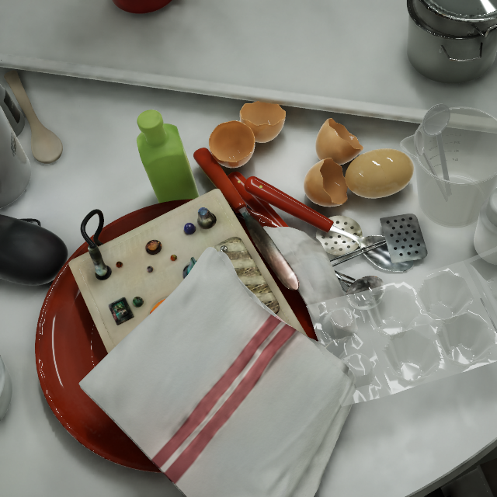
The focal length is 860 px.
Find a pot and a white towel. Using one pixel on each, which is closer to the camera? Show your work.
Pot: at (456, 50), depth ≈ 81.9 cm
White towel: at (247, 374), depth ≈ 65.9 cm
Comparison: 65.9 < 81.9
Closer: white towel
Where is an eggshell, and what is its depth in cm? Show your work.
Location: (228, 138)
Opposite edges: (231, 120), (231, 167)
Span in pixels = 167 - 120 = 47 px
Real span ≈ 4.6 cm
Distance = focal length * real span / span in pixels = 860 * 4.6 / 47 = 84.2 cm
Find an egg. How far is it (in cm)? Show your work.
Location: (389, 168)
Opposite edges: (345, 173), (413, 173)
Span in pixels = 413 - 345 = 68 px
Real span ≈ 6.2 cm
Distance = focal length * real span / span in pixels = 860 * 6.2 / 68 = 78.4 cm
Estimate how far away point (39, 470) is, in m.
0.71
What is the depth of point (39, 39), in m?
0.96
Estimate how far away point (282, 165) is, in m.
0.84
